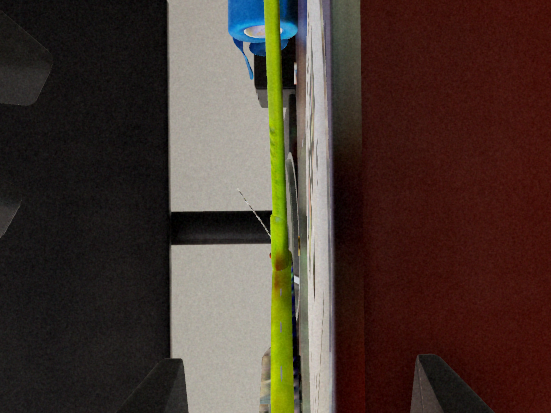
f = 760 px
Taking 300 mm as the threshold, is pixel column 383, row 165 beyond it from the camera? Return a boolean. false
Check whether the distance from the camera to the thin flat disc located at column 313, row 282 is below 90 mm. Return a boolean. false
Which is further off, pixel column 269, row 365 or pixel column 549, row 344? pixel column 269, row 365
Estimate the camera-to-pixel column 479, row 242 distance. 132 mm
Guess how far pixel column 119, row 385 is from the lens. 780 mm
